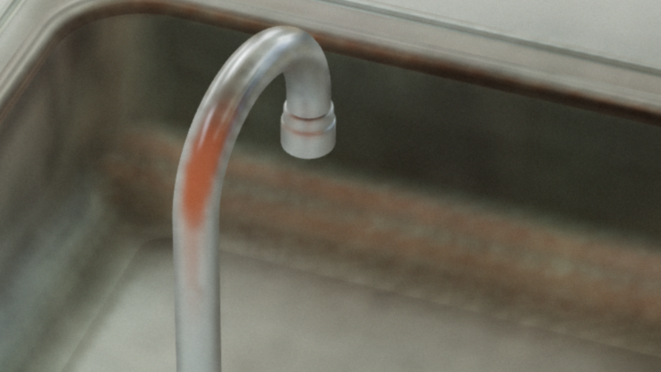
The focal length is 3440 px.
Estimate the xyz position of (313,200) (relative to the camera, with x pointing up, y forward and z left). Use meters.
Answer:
(-0.007, 1.761, 0.008)

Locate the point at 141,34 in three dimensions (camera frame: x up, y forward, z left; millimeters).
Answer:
(77, 1744, 96)

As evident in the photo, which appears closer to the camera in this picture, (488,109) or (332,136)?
(332,136)

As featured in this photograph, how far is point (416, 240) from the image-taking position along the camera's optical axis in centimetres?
174.5

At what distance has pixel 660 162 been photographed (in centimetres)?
168.0

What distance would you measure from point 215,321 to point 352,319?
0.399 meters

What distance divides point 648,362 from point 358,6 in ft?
0.751

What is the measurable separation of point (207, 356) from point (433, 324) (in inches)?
15.64

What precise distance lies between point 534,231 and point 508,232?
0.014 m

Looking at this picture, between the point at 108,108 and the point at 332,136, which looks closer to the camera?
the point at 332,136

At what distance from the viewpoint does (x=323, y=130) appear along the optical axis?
135.5cm

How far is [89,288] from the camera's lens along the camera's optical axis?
1.731 metres

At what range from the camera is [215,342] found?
4.357 ft

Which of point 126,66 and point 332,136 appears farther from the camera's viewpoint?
point 126,66

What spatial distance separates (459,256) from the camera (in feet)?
5.704

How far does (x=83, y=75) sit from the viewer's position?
1.744 m

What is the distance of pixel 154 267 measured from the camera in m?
1.746
